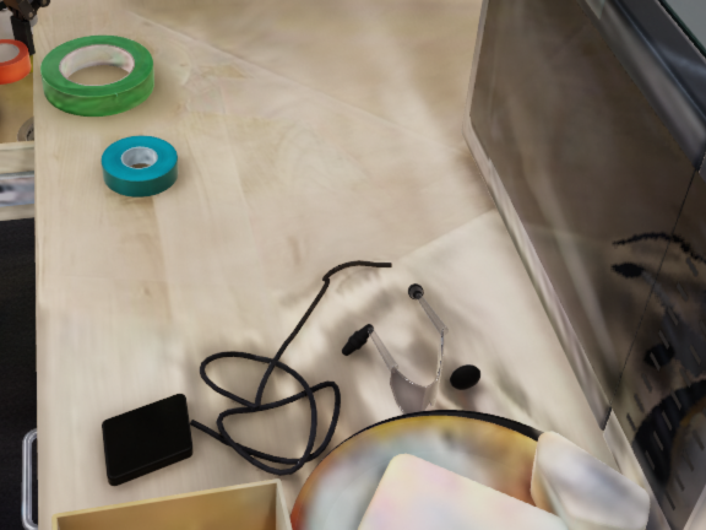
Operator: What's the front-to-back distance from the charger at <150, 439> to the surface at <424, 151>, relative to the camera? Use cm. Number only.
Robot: 29.7
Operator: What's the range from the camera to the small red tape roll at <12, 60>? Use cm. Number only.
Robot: 100.8
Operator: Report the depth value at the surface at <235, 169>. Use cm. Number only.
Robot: 102.7
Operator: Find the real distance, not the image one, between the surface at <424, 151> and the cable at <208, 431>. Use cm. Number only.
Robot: 41.2
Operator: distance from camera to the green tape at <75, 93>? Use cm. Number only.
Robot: 106.2
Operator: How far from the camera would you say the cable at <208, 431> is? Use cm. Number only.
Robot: 78.3
